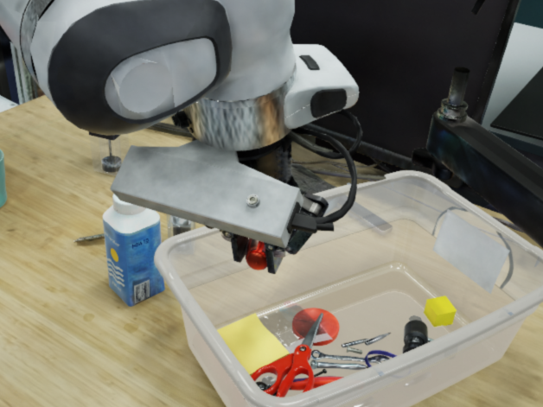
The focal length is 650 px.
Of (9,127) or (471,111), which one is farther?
(9,127)

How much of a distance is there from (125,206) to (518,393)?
0.505 meters

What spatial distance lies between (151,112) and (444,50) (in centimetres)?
66.1

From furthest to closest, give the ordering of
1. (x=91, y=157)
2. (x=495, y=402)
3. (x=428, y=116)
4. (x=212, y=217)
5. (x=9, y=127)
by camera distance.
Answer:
(x=9, y=127) → (x=91, y=157) → (x=428, y=116) → (x=495, y=402) → (x=212, y=217)

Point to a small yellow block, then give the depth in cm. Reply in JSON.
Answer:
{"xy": [434, 310], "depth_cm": 81.4}

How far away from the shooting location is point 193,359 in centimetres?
76.0

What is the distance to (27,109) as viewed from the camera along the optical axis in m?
1.268

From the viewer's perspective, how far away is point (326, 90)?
0.473 m

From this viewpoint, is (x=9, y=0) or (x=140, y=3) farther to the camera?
(x=9, y=0)

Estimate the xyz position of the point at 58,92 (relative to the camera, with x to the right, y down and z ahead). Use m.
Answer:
(-0.119, -0.062, 0.362)

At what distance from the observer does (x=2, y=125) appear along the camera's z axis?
3.961ft

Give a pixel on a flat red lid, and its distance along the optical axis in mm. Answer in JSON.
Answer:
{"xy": [325, 324], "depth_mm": 802}

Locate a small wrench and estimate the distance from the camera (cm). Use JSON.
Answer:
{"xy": [338, 357], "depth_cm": 76.7}

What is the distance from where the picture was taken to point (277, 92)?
446mm

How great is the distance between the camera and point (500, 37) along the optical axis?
34.92 inches

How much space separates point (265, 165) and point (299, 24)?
2.024ft

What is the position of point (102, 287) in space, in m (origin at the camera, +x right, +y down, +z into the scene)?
(-0.224, 0.111, 0.855)

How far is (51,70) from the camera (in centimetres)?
35.4

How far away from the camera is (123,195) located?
0.464 metres

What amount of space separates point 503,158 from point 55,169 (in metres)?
0.863
